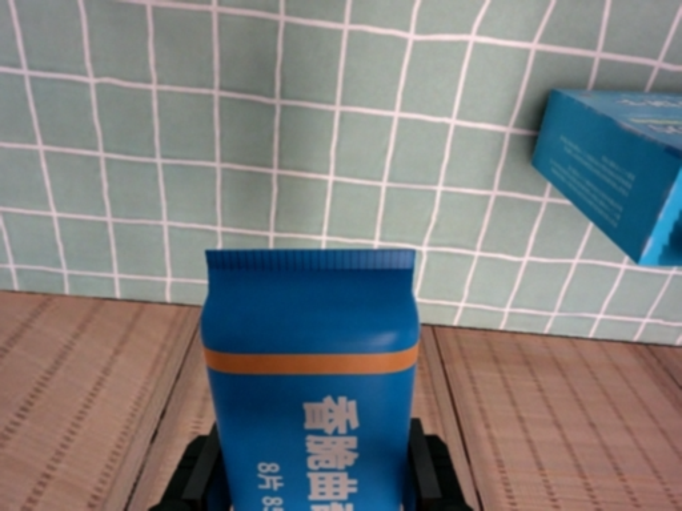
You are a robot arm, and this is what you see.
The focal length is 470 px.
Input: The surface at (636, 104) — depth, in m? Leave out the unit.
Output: 0.265
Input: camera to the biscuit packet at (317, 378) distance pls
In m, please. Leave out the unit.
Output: 0.111
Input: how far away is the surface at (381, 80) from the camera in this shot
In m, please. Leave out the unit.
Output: 0.299
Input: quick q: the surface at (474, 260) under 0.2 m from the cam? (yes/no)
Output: No.
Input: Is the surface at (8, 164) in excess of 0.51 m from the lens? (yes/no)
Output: No.
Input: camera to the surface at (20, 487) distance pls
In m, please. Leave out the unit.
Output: 0.558
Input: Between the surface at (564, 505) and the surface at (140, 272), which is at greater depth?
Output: surface at (564, 505)
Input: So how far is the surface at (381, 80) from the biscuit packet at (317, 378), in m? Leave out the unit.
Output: 0.236
